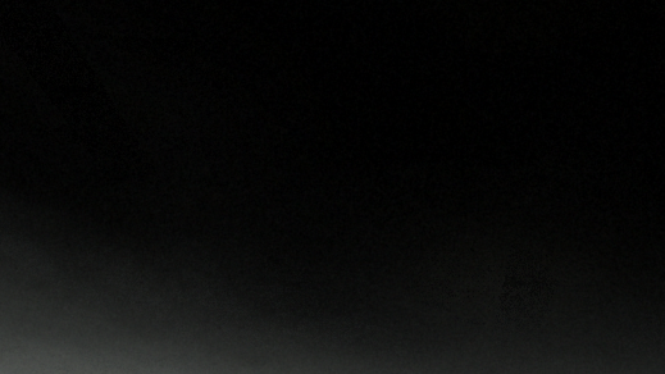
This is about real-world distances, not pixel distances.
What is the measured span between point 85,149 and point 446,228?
0.125 meters

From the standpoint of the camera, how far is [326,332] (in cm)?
26.0

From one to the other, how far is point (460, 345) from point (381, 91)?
16.2 cm

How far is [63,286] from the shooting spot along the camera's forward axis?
0.281 m

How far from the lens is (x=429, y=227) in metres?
0.169

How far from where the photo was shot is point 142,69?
0.479ft

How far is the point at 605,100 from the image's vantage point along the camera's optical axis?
0.361 feet

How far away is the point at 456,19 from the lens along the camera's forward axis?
0.106 metres

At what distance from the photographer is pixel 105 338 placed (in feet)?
1.097

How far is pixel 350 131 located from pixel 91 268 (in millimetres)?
170

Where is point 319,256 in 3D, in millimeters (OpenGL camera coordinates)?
(-2, -28, -202)

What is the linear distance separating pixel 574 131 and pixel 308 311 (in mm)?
164

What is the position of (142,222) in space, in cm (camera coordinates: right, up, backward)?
(-7.1, -1.4, -21.2)

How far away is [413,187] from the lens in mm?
155

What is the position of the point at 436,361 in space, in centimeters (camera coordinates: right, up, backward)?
(6.0, -9.6, -26.1)

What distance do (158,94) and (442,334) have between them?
0.166m

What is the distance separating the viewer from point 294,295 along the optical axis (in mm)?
234
